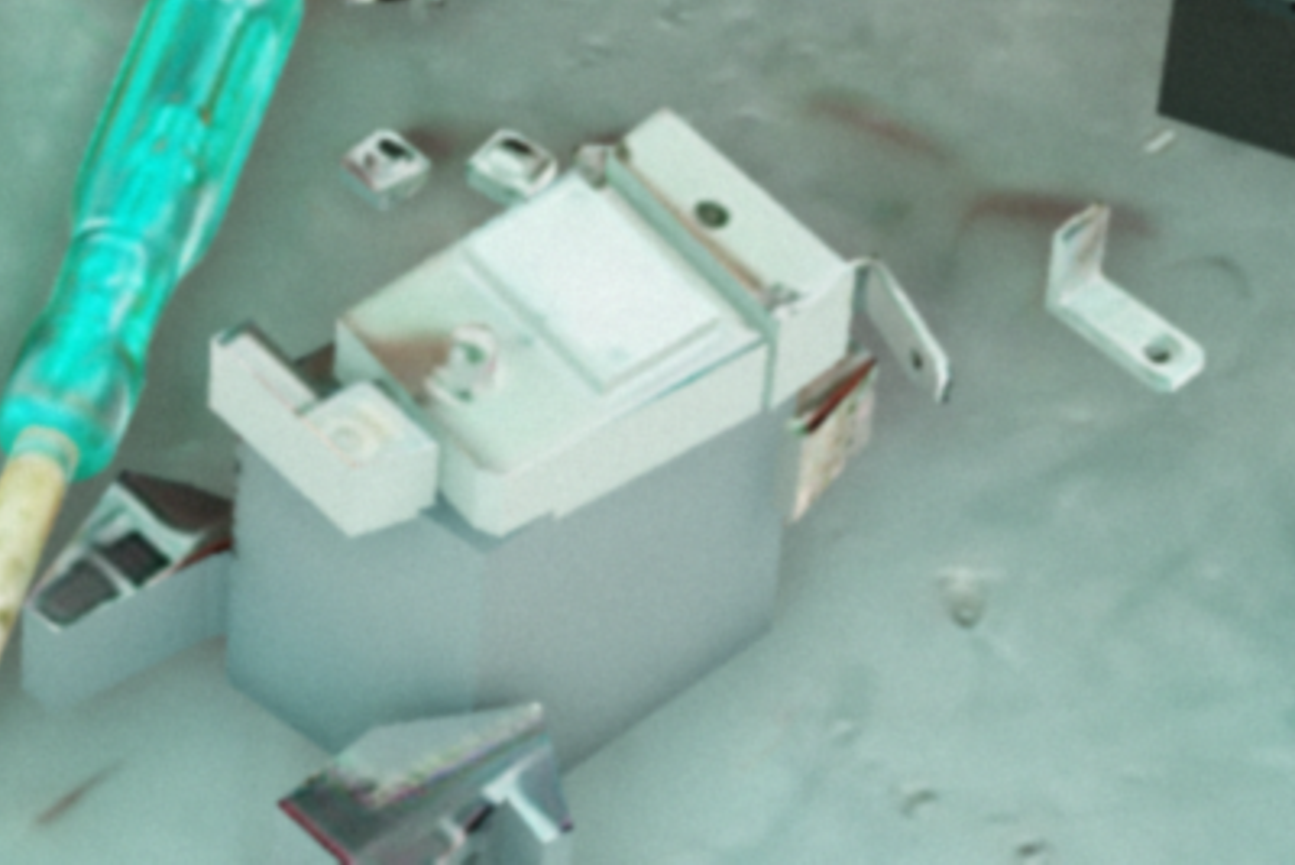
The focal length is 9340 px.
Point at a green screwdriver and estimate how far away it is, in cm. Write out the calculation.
Location: (186, 150)
Edges: (6, 380), (125, 428)
Span in the image = sqrt((125 - 6)**2 + (428 - 380)**2) = 128 px
Actual span ~ 1.7 cm
Distance = focal length * actual span / span in the image = 9340 * 1.7 / 128 = 124.0 cm
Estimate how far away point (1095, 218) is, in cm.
126.1
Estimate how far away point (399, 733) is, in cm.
117.2
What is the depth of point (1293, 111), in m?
1.239
